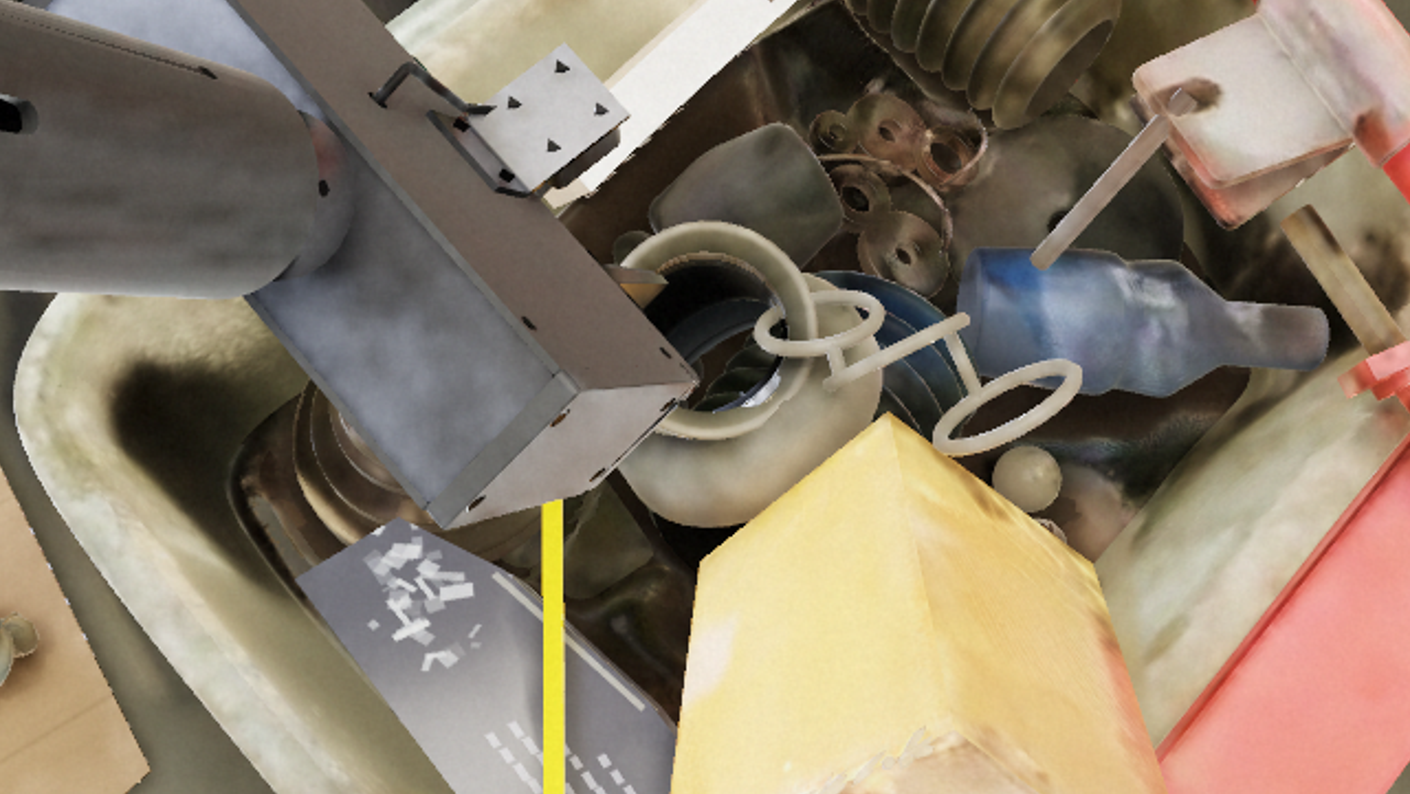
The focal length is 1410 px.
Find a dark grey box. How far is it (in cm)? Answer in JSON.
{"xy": [449, 667], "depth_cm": 51.1}
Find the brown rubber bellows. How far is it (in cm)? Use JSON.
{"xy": [999, 49], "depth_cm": 65.8}
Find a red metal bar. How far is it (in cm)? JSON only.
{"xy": [1305, 115], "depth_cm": 55.0}
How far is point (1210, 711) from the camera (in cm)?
52.0
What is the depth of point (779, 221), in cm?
62.6
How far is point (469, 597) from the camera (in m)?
0.520
